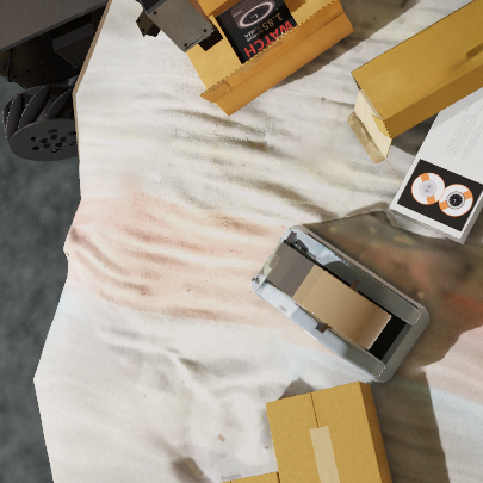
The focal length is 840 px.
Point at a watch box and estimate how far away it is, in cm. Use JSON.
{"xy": [466, 177], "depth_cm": 98.8}
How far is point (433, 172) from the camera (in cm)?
100.4
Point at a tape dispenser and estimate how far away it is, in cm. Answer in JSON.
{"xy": [363, 314], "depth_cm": 90.4}
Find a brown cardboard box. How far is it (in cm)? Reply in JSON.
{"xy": [354, 477], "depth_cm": 93.9}
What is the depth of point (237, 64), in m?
1.10
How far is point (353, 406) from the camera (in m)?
0.95
